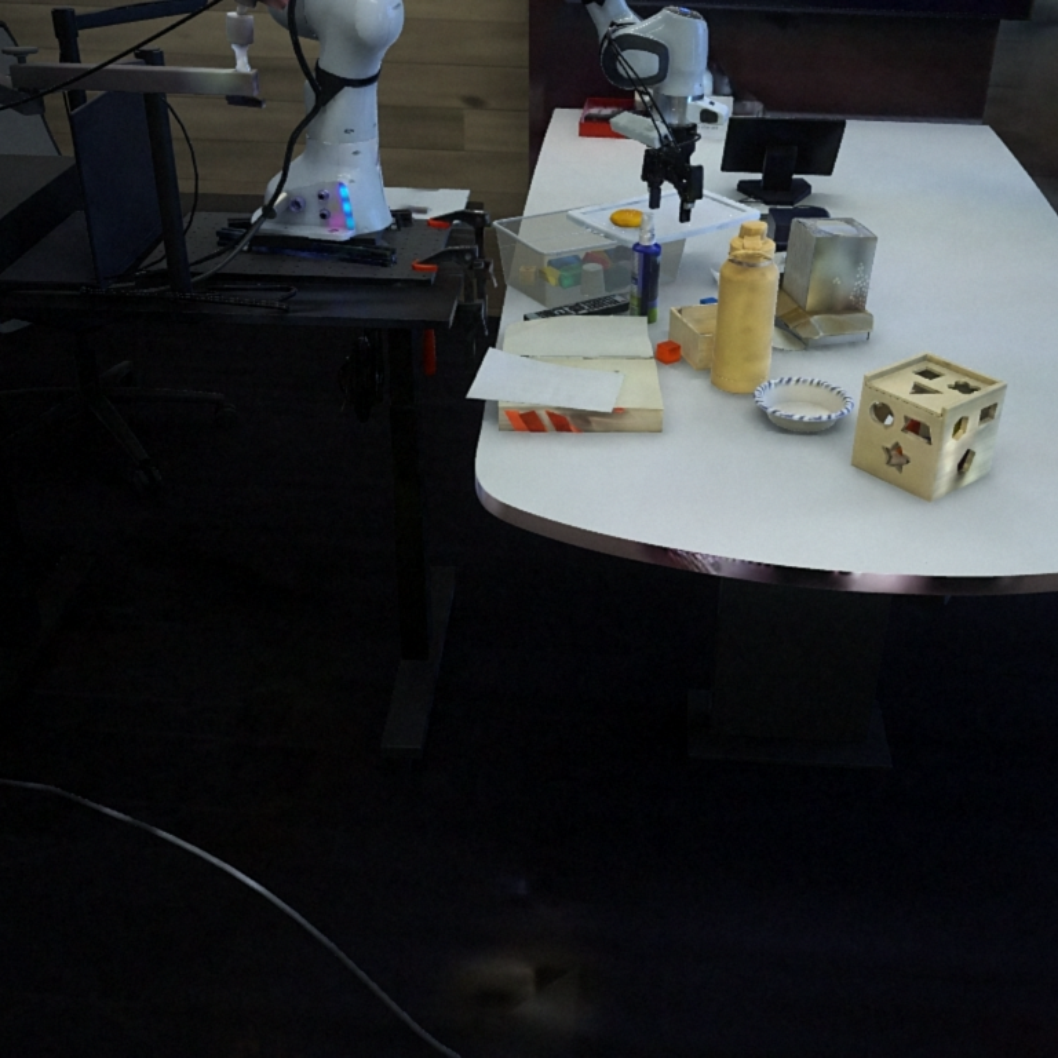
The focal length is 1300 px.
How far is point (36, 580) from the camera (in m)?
2.906
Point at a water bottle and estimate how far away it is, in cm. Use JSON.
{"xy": [733, 356], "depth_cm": 202.4}
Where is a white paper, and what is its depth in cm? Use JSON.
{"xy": [555, 390], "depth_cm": 194.9}
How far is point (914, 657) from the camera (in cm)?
273.5
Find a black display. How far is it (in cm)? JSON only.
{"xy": [803, 153], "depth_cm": 294.3}
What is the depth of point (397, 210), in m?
2.231
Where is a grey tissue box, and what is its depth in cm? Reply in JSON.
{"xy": [834, 244], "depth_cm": 217.9}
